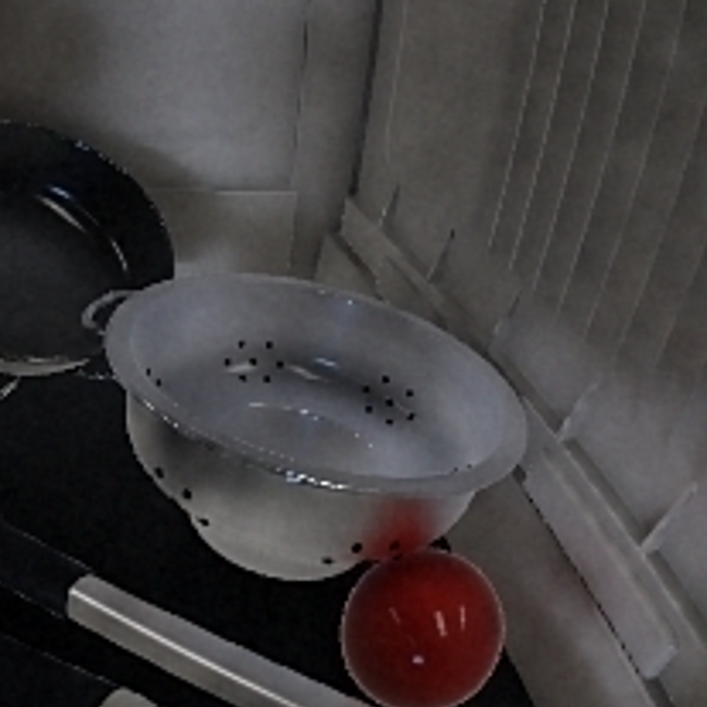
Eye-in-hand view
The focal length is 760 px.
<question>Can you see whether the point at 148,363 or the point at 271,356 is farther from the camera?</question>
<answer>The point at 271,356</answer>
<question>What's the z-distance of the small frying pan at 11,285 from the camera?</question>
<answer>Around 0.203 m</answer>
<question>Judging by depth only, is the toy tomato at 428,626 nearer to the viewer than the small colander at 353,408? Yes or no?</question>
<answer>Yes</answer>
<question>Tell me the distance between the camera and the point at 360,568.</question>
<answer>Around 0.205 m</answer>
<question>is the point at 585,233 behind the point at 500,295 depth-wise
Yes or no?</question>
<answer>No</answer>
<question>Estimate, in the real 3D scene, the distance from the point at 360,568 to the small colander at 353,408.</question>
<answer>Around 0.046 m</answer>
